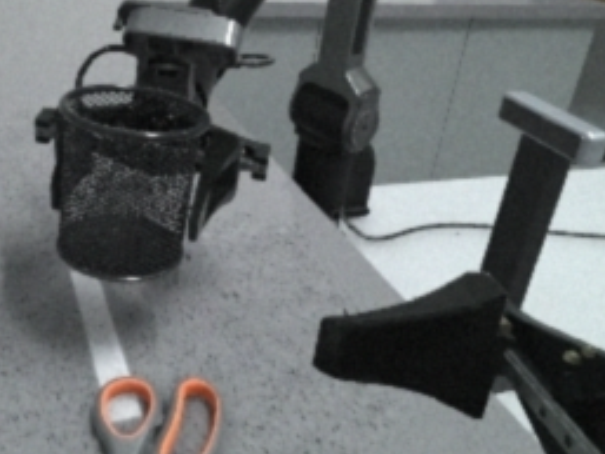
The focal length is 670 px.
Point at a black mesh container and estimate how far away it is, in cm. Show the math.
Location: (154, 264)
Opposite edges: (132, 282), (135, 85)
Apparent size = sqrt((135 - 132)^2 + (282 - 85)^2) = 197 px
Physical size ≈ 12.8 cm
Distance = focal length * physical size / apparent size = 670 * 12.8 / 197 = 43.5 cm
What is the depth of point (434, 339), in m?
0.26
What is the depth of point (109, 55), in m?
1.03
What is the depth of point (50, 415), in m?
0.39
